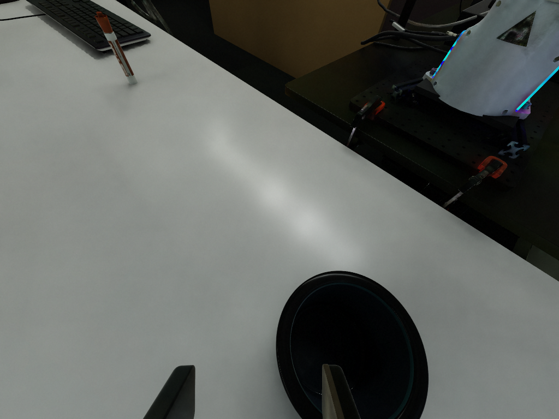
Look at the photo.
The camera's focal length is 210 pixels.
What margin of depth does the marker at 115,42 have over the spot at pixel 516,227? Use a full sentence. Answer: With the spot at pixel 516,227 set to zero depth, the marker at 115,42 sits at 4.2 inches.
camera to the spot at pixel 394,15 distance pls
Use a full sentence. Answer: The spot at pixel 394,15 is at a depth of 27.4 inches.
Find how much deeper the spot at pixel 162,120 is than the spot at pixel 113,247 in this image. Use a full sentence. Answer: Along the optical axis, the spot at pixel 162,120 is offset behind the spot at pixel 113,247 by 5.6 inches.
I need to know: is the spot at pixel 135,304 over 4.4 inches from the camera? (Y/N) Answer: Y
